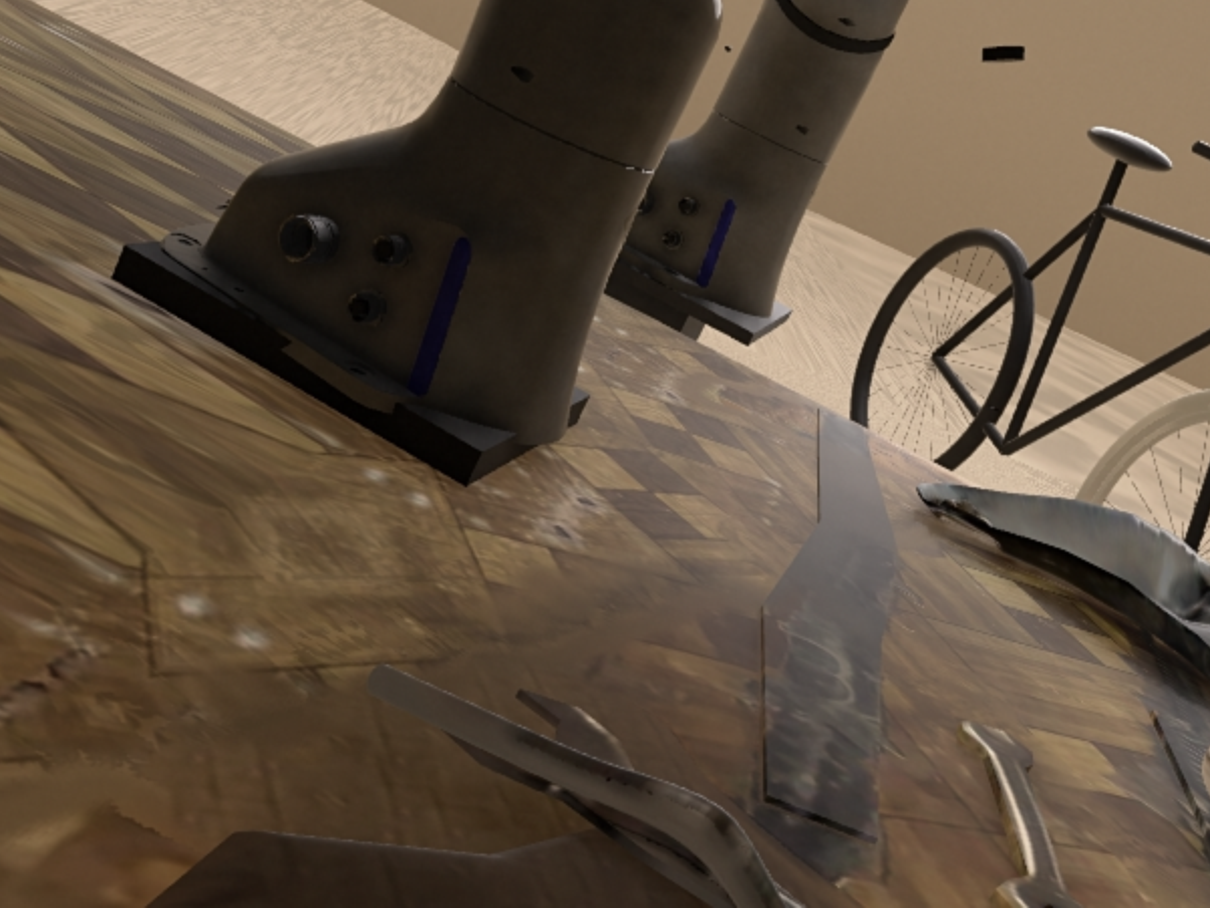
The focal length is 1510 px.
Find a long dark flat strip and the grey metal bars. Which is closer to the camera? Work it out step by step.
Long dark flat strip: pixel (824, 649), depth ≈ 67.3 cm
Grey metal bars: pixel (574, 768), depth ≈ 44.6 cm
Depths: 44.6 < 67.3
Closer to the camera: grey metal bars
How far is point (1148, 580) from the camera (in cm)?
100.7
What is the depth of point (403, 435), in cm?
68.3
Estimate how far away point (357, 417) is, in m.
0.690
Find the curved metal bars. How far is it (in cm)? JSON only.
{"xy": [663, 852], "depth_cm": 44.3}
